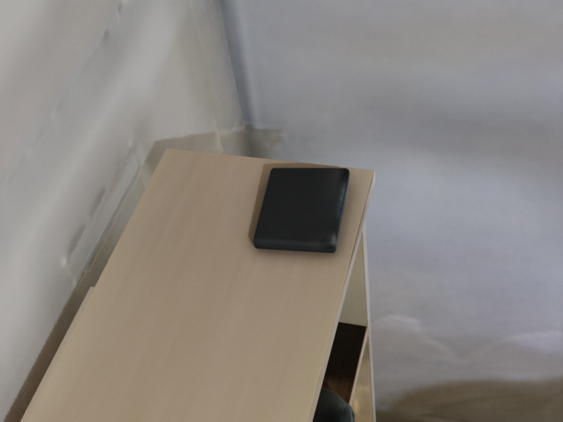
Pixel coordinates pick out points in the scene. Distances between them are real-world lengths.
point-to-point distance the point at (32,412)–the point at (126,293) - 14.8cm.
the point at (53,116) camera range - 79.4cm.
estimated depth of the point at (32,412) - 72.6cm.
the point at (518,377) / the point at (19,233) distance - 128.0cm.
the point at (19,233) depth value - 75.9cm.
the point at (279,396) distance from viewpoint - 70.8cm.
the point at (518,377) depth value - 172.4cm.
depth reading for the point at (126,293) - 80.8cm.
